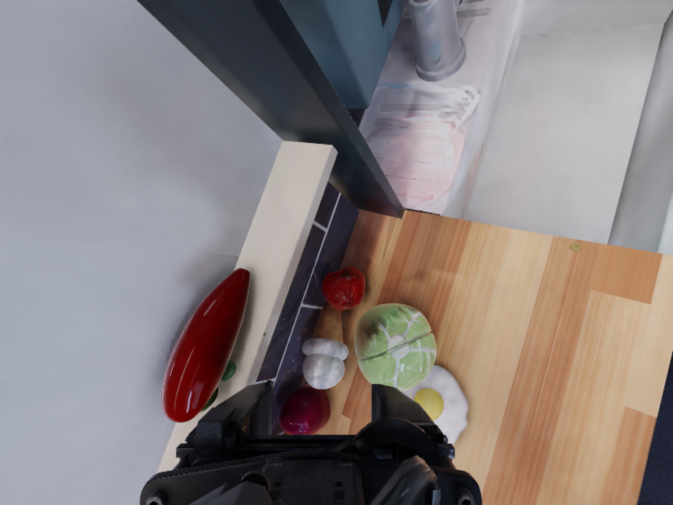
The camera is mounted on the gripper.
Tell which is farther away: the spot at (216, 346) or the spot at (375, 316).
The spot at (375, 316)
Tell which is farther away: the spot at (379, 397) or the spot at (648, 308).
The spot at (648, 308)
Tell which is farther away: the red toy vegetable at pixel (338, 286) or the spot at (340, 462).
The red toy vegetable at pixel (338, 286)
